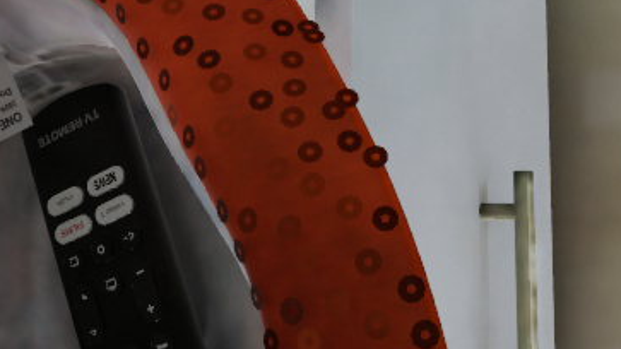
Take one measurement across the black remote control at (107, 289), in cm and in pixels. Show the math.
Real span: about 3.8 cm
Opposite edges: (66, 303), (181, 267)
Apparent span = sqrt((181 - 66)^2 + (303 - 267)^2) = 121 px
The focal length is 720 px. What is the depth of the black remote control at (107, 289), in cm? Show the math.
Distance = focal length * real span / apparent span = 720 * 3.8 / 121 = 22.6 cm
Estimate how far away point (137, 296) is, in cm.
20.9
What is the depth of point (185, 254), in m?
0.232
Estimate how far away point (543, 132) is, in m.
0.465
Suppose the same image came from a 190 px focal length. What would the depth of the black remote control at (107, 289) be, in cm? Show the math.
Distance = focal length * real span / apparent span = 190 * 3.8 / 121 = 6.0 cm
